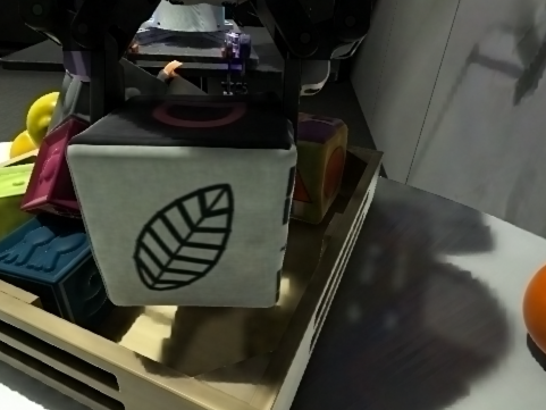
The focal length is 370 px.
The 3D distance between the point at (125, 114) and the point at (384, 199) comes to 12.1 inches.
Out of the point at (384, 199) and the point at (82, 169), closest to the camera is the point at (82, 169).
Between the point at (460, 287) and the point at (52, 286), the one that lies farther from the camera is the point at (460, 287).
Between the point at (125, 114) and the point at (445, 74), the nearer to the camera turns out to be the point at (125, 114).
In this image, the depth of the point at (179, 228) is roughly 5.4 inches.
